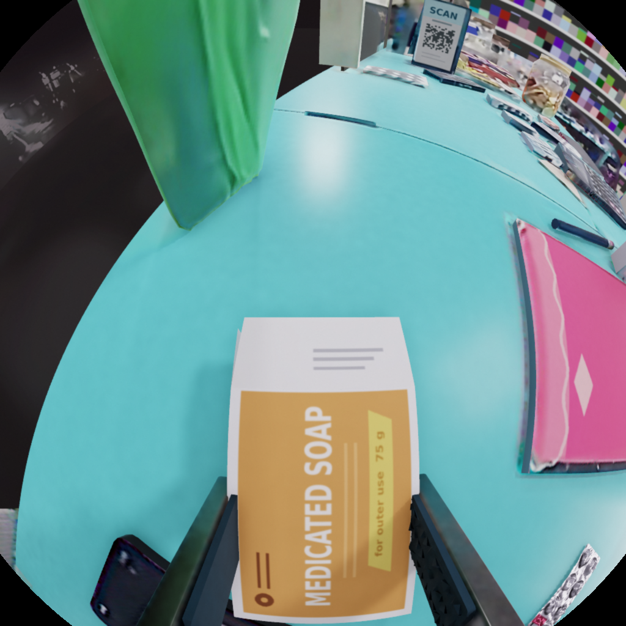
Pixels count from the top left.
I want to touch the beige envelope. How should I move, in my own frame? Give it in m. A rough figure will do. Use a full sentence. For the jaws to reach the beige envelope, they need to travel 0.35 metres right, 0.23 metres up and 0.16 metres forward.
